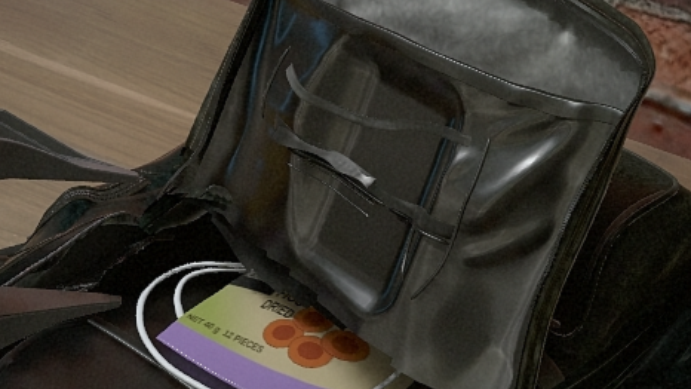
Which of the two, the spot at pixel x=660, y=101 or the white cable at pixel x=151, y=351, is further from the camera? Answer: I'd go with the spot at pixel x=660, y=101.
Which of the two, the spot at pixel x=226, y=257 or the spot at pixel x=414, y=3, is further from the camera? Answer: I'd go with the spot at pixel x=226, y=257.
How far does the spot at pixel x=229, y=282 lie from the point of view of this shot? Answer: Approximately 1277 mm.
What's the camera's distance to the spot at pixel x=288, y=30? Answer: Roughly 1180 mm from the viewpoint.
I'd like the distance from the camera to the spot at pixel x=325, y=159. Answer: 1149 mm.
